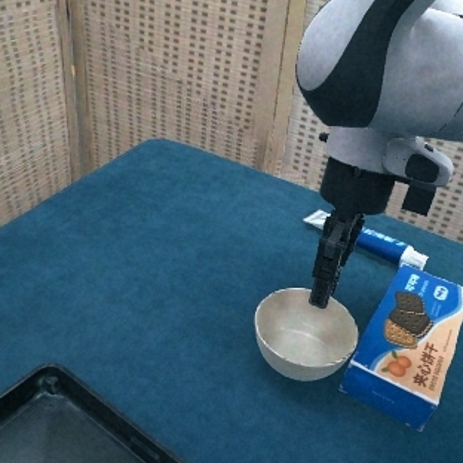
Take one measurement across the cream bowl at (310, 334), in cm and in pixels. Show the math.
Real size ≈ 11.9 cm
Opposite edges: (255, 334), (357, 334)
Size in the image = 357 − 255 = 102 px
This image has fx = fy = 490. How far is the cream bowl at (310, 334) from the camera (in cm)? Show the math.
Depth = focal length × real size / size in the image = 490 × 11.9 / 102 = 57.2 cm
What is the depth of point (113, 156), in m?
1.223
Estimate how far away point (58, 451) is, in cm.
46.0
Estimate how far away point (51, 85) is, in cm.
108.1
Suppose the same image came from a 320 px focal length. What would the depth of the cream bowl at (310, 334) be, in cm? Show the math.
Depth = focal length × real size / size in the image = 320 × 11.9 / 102 = 37.3 cm
